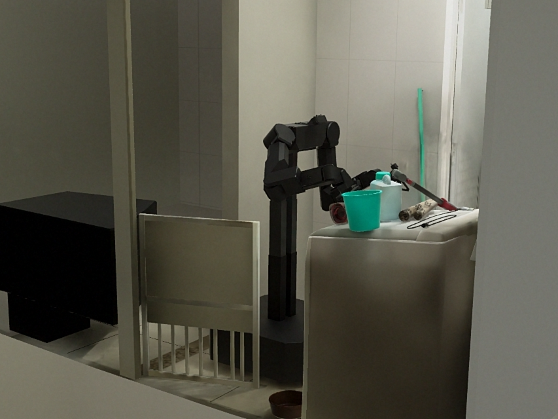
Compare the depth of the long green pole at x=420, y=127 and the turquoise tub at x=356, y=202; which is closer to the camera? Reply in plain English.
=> The turquoise tub is closer.
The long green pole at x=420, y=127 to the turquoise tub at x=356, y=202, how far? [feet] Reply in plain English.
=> It's about 5.2 ft.
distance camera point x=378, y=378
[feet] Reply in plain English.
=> Depth: 11.2 ft.
